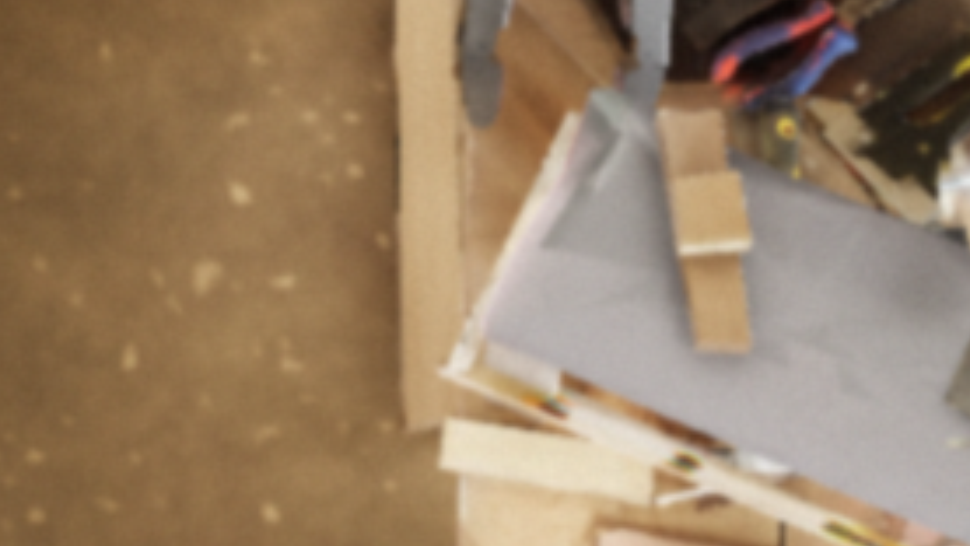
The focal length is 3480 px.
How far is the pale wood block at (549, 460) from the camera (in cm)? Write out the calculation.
Real size ~ 14.8 cm
Edges: (441, 440), (650, 479)
Apparent size = sqrt((650 - 441)**2 + (479 - 440)**2) = 213 px
Distance from the camera = focal length * real size / apparent size = 3480 * 14.8 / 213 = 241.8 cm
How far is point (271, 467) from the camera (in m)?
3.365
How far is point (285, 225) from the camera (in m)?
3.482
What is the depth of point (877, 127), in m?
2.572
